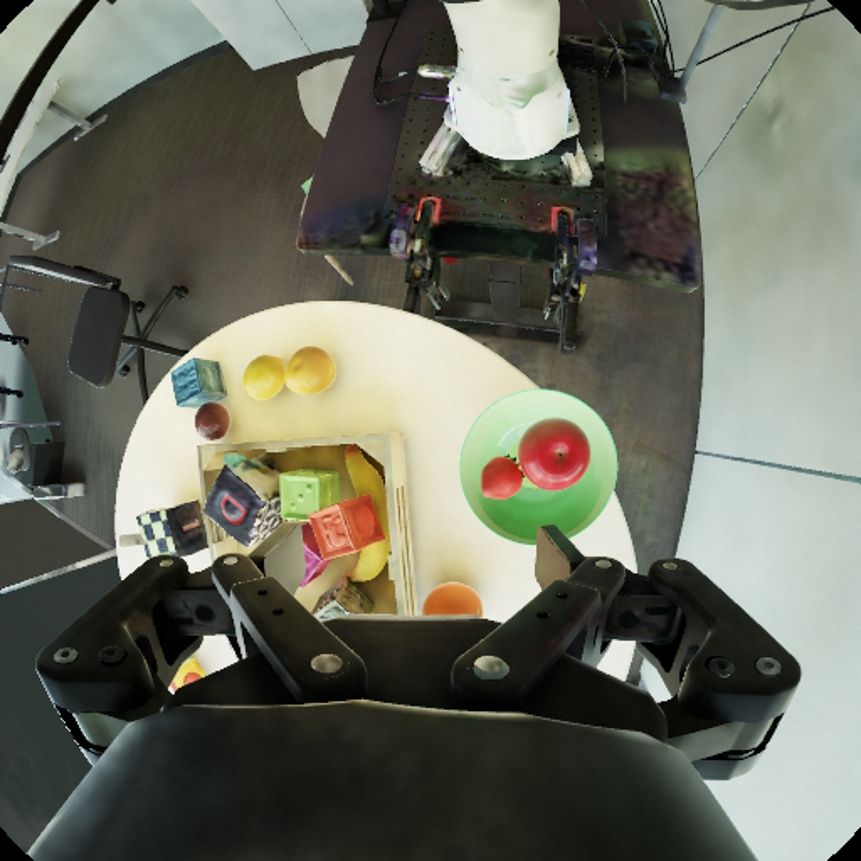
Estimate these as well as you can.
* **tool-frame up/down offset to the plum:** Up by 0.03 m
* **the yellow orange fruit at (305, 367) forward distance from tips along the gripper's pointing direction:** 0.30 m
* **finger alignment to the yellow orange fruit at (305, 367):** Left by 0.14 m and up by 0.09 m
* **the plum left/right of gripper:** Left
* **the red apple vs the surface at (446, 579) closer to fingers:** The red apple
